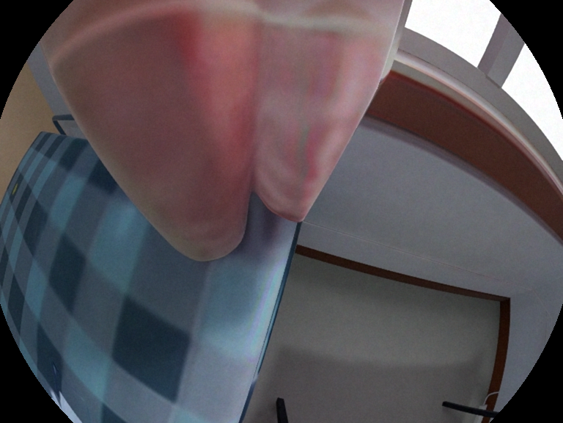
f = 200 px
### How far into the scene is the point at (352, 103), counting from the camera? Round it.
9 centimetres

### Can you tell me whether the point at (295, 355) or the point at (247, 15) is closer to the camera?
the point at (247, 15)

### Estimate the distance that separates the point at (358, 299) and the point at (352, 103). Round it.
84 centimetres

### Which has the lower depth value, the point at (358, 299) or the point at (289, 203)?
the point at (289, 203)

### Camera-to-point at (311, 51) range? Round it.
8 centimetres

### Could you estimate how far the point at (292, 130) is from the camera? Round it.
12 centimetres

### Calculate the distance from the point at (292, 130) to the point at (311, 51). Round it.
5 centimetres

